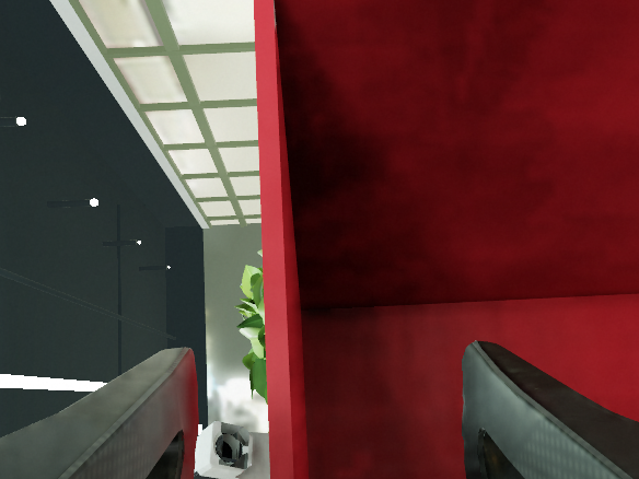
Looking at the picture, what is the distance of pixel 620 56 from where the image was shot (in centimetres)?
13.4

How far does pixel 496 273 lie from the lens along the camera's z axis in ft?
0.979

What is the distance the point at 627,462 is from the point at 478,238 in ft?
0.611

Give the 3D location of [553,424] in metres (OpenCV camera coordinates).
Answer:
(0.025, 0.020, 0.074)

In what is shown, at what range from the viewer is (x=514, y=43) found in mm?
128

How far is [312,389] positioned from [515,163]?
19.2cm

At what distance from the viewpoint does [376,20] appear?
119mm

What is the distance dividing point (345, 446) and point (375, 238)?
0.451 ft

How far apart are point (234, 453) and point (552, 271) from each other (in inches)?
10.91

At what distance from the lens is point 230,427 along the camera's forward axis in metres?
0.481

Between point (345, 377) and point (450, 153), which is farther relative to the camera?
point (345, 377)

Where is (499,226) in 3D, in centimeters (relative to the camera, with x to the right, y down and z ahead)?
(6.0, -0.4, 23.4)

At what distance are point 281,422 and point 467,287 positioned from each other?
0.242m

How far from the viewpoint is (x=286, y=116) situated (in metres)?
0.150

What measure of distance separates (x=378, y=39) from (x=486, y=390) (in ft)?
0.207

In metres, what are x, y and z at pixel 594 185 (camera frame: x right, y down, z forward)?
(0.078, -0.015, 0.200)

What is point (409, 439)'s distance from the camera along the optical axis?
1.097 feet

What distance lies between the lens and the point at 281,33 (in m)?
0.121

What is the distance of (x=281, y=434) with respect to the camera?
0.089m
